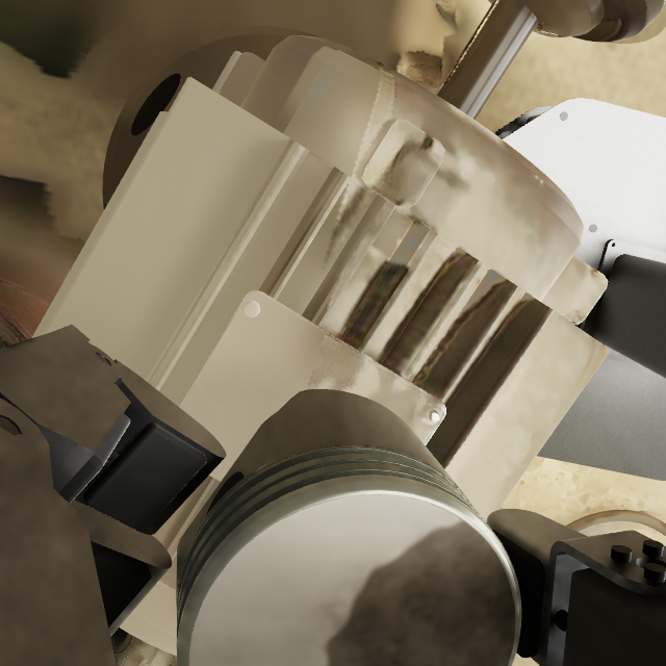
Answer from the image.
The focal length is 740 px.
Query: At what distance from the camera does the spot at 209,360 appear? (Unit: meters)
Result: Around 0.221 meters.
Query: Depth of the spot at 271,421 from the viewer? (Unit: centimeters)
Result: Around 16.9 centimeters.
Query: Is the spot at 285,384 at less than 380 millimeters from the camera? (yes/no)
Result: Yes.
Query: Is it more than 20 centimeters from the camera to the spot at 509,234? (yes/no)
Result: Yes.
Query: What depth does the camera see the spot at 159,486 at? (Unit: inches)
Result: Around 5.9 inches.
